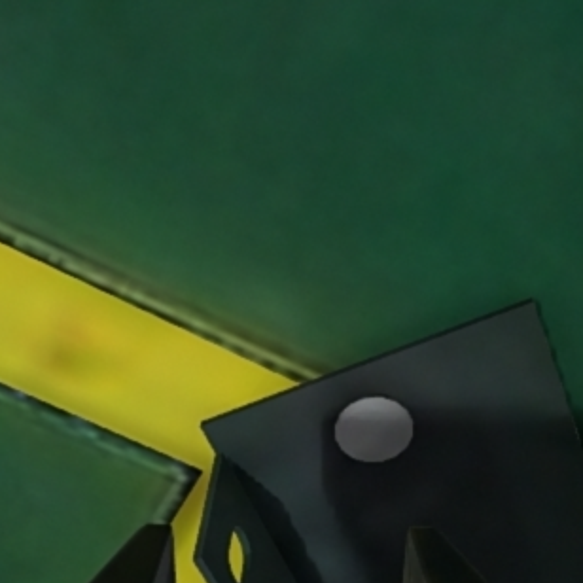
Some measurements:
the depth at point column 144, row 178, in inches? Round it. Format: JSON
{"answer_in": 6}
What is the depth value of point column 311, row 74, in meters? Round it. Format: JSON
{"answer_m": 0.13}
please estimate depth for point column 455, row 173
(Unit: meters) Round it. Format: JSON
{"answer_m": 0.14}
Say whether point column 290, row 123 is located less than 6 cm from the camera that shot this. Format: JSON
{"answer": false}
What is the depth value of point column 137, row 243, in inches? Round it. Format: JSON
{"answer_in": 6}
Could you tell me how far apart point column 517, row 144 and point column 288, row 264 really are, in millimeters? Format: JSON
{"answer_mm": 32}
